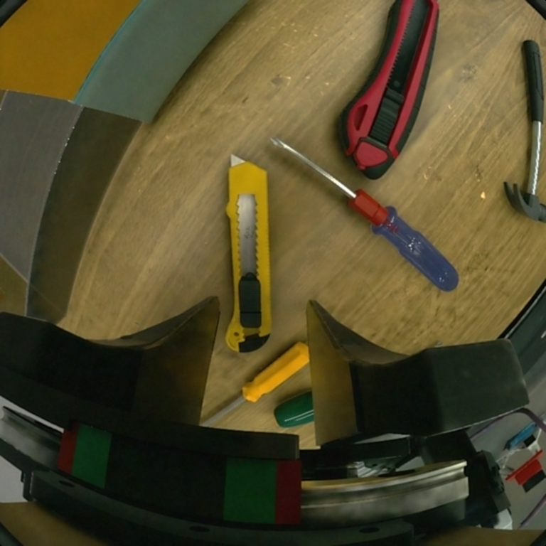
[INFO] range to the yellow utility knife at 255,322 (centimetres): 17.1
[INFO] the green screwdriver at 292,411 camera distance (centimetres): 19.7
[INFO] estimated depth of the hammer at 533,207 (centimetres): 13.7
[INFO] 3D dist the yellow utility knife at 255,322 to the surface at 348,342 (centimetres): 9.6
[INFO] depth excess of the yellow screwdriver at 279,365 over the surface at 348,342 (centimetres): 10.6
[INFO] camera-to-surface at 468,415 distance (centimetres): 2.6
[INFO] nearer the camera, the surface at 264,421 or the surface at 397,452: surface at 397,452
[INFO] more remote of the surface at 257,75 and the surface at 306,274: surface at 306,274
